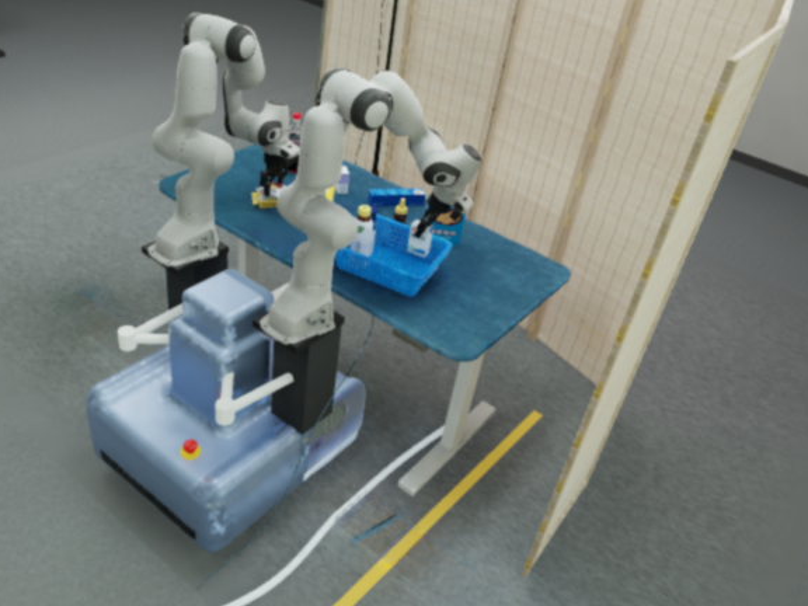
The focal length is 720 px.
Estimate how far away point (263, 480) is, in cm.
219.5
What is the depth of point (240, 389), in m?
2.226
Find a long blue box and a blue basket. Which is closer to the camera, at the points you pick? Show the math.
Long blue box: pixel (385, 198), depth ≈ 270.9 cm
Blue basket: pixel (411, 284), depth ≈ 223.1 cm
Comparison: 223.1 < 270.9
Answer: blue basket
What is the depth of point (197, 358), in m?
2.153
